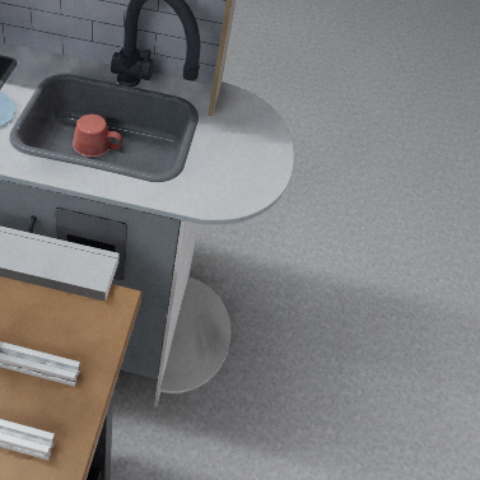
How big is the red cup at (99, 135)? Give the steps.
Physical size ≈ 6.8 cm
Edge pixels: (74, 135), (120, 135)
Size in pixels = 120 - 74 = 46 px
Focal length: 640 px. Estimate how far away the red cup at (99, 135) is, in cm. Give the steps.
Distance = focal length · physical size / size in pixels = 640 · 6.8 / 46 = 94.6 cm
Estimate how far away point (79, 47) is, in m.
1.000
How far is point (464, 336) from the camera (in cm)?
136.3
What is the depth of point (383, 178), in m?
1.680
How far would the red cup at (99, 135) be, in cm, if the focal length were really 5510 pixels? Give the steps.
Distance = focal length · physical size / size in pixels = 5510 · 6.8 / 46 = 814.5 cm
